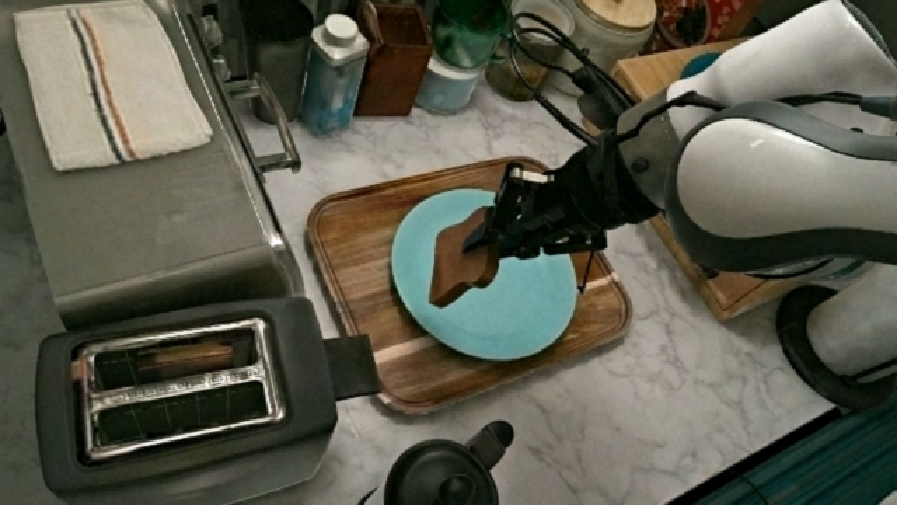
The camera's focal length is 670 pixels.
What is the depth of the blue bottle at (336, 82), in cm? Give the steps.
Physical size ≈ 7.1 cm
Edge pixels: (305, 77), (358, 87)
Apparent size = sqrt((358 - 305)^2 + (87 - 77)^2) = 54 px
Distance = focal length * physical size / apparent size = 670 * 7.1 / 54 = 88.1 cm
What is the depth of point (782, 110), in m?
0.372
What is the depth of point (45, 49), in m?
0.642
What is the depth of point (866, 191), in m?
0.328
